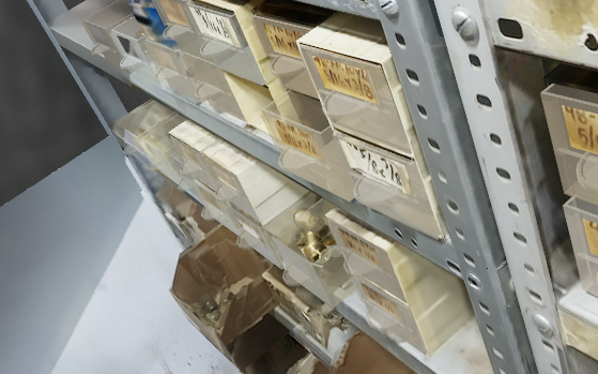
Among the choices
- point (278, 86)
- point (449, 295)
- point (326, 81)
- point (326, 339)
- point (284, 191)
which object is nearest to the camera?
point (326, 81)

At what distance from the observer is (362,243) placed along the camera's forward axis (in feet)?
2.262

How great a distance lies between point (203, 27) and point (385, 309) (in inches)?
11.90

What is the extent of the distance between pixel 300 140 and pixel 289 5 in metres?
0.099

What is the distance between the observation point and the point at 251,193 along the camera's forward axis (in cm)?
85.1

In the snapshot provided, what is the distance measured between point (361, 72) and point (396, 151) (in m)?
0.059

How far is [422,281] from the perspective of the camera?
0.687 meters

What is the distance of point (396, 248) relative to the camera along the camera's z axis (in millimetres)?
658

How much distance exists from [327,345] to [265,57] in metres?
0.535

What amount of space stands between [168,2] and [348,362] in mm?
451

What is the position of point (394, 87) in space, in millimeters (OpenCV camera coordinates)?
(55, -58, 462)

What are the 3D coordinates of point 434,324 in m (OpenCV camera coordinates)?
(0.123, 0.124, 0.714)

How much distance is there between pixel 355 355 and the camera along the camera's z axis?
921 mm

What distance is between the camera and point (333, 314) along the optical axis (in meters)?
1.109

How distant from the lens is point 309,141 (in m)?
0.588

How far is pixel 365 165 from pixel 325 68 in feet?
0.249

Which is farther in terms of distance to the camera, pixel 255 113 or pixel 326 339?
pixel 326 339

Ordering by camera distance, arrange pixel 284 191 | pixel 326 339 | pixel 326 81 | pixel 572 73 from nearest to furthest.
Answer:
1. pixel 572 73
2. pixel 326 81
3. pixel 284 191
4. pixel 326 339

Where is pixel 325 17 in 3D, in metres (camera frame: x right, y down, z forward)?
(0.018, -0.113, 0.535)

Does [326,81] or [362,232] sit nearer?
[326,81]

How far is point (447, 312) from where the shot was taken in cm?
71.9

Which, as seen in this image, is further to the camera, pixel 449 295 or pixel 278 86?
pixel 449 295

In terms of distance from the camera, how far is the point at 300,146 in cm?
60.8
